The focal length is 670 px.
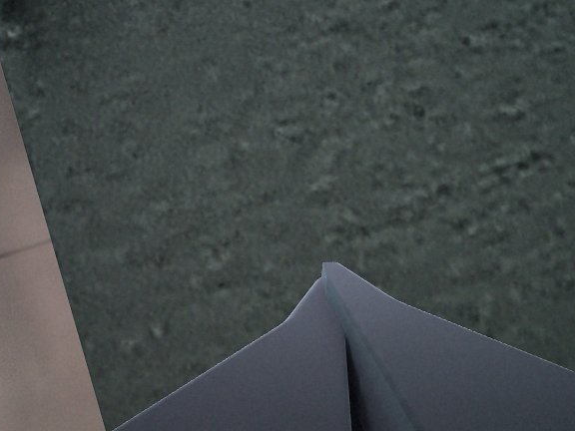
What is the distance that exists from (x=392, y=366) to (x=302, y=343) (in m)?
0.019

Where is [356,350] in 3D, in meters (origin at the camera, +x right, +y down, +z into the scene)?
(0.007, 0.014, 0.069)

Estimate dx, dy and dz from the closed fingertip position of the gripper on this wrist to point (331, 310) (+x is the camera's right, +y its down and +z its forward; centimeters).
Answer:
(-0.1, -0.3, -3.1)

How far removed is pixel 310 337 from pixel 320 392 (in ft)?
0.059

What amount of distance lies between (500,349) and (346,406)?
1.6 centimetres

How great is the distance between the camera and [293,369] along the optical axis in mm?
63

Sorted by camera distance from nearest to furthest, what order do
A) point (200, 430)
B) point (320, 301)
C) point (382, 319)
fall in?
point (200, 430) < point (382, 319) < point (320, 301)

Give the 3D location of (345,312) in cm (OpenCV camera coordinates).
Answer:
(0.7, 1.1, 7.7)

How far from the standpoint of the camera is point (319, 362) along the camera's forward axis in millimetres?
66

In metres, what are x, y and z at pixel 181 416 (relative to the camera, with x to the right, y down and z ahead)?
(-0.008, 0.016, 0.052)

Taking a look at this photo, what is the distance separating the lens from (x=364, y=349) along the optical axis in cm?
6.3

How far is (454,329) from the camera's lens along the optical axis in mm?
67

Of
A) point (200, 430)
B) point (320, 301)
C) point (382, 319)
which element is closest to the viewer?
point (200, 430)

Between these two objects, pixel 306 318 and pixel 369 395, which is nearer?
pixel 369 395

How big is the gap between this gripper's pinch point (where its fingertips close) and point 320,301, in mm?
25

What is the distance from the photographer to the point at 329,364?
6.5 centimetres

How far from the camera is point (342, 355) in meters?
0.068

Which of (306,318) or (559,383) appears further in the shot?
(306,318)

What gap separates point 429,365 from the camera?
5.5 cm

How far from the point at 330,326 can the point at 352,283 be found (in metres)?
0.014

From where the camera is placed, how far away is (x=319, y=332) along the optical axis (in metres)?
0.077

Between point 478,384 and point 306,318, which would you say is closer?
point 478,384

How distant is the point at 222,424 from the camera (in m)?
0.050

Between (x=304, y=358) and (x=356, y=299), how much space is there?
1.7cm
